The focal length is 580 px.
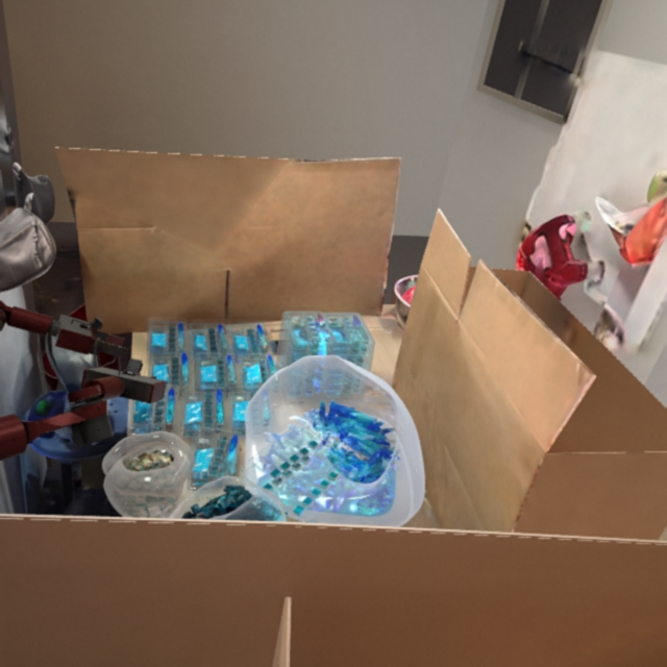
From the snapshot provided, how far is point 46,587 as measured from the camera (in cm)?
42.4

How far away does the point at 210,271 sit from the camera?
1683 millimetres

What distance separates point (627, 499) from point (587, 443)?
0.294 metres

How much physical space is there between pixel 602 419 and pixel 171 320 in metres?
1.198

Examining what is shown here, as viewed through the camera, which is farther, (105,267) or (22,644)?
(105,267)

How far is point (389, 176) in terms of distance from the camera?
5.567 feet

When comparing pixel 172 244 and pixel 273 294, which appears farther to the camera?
pixel 273 294

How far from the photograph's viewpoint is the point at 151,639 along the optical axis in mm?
483

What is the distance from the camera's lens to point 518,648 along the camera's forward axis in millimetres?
544

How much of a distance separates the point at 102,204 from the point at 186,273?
30.0 cm

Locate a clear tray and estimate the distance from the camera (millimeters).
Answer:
(207,331), 1681 millimeters

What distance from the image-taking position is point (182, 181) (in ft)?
4.851

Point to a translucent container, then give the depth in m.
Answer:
(277, 470), 1.197 m

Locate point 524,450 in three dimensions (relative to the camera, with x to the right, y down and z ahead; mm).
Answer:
(310, 190, 933)

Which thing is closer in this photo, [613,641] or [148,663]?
[148,663]

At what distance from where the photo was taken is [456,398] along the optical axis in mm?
1210

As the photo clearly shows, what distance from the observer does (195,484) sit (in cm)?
124.3

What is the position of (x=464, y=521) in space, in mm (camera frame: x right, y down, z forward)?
(259, 372, 1138)

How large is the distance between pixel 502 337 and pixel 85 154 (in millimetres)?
1033
